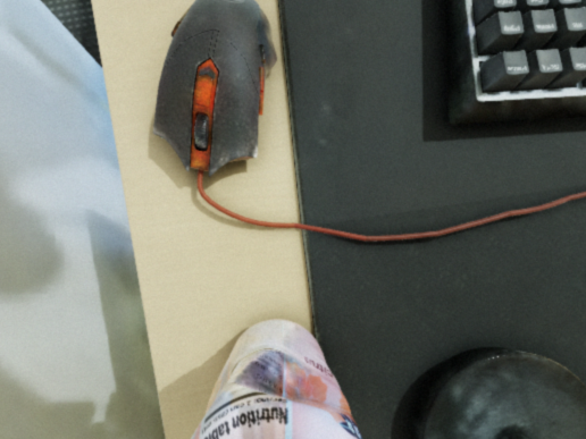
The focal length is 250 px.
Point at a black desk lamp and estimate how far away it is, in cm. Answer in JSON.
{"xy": [483, 406], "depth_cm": 16.4}
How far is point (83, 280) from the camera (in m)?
0.577
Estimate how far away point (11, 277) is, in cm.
42.6
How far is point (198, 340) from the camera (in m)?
0.189
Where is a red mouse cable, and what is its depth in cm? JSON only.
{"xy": [519, 211], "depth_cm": 17.4}
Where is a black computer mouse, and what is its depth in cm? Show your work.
Position in the image: (237, 56)
Edge pixels: (162, 70), (264, 91)
Size in pixels = sqrt((264 - 162)**2 + (91 - 70)**2) = 104 px
Actual size ~ 6.3 cm
Depth = focal length * actual size / size in pixels = 250 * 6.3 / 104 = 15.1 cm
